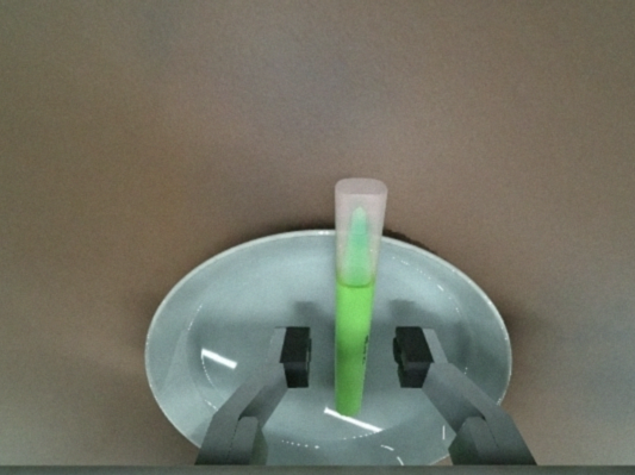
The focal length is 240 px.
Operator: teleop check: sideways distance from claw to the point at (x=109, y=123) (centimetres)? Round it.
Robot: 10 cm left
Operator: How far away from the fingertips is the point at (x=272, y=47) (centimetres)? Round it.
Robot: 12 cm
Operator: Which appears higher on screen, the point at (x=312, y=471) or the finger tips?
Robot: the finger tips
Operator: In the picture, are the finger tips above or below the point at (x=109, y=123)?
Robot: below
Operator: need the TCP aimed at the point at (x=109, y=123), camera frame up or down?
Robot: up
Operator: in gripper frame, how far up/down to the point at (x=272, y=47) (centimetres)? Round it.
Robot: 11 cm up
